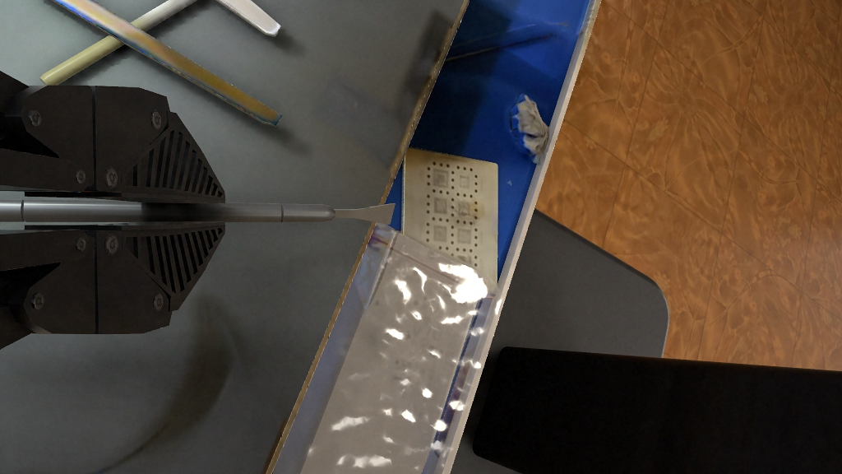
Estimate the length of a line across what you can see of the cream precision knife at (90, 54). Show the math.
True size ≈ 3.4 cm
Opposite edges: (43, 83), (117, 39)
Size in the image = √((117 - 43)² + (83 - 39)²) = 86 px
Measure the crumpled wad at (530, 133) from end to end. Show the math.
True size ≈ 4.5 cm
Opposite edges: (515, 104), (542, 155)
Size in the image = √((542 - 515)² + (155 - 104)²) = 58 px
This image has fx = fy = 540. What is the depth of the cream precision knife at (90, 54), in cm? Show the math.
Distance = focal length · true size / size in the image = 540 · 3.4 / 86 = 21.3 cm
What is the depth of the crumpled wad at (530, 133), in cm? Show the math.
Distance = focal length · true size / size in the image = 540 · 4.5 / 58 = 41.9 cm
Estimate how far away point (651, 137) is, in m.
1.45
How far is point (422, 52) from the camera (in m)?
0.31
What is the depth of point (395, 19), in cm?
30.2
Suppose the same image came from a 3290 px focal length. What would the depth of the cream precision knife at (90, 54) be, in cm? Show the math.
Distance = focal length · true size / size in the image = 3290 · 3.4 / 86 = 130.1 cm
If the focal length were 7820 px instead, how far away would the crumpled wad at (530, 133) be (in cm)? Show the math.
Distance = focal length · true size / size in the image = 7820 · 4.5 / 58 = 606.7 cm
